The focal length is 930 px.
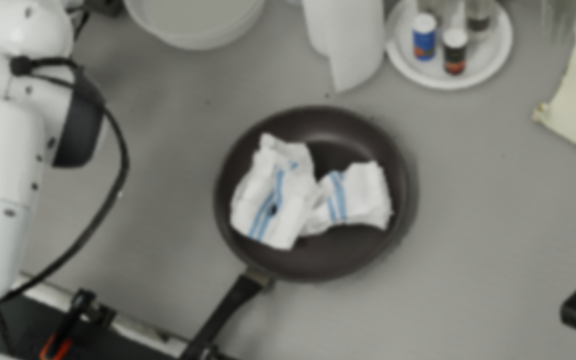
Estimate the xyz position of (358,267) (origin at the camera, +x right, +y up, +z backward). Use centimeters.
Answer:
(10.9, -13.4, -142.9)

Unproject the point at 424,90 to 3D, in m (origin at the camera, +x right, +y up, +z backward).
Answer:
(0.239, 0.157, -1.615)

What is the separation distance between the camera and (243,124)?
1.635 metres

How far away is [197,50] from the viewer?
5.632 ft

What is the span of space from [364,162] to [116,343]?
494mm

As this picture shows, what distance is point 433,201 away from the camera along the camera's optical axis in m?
1.519

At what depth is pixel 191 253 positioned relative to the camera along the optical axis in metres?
1.541

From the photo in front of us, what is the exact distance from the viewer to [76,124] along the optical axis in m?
1.054

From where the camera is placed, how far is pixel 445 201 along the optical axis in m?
1.516

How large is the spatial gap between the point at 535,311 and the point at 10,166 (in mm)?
826

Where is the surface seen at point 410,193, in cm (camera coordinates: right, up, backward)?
(20.2, -2.3, -153.2)

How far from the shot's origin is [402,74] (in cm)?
163.6

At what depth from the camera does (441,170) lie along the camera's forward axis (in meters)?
1.543

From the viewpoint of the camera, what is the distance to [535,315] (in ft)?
4.629
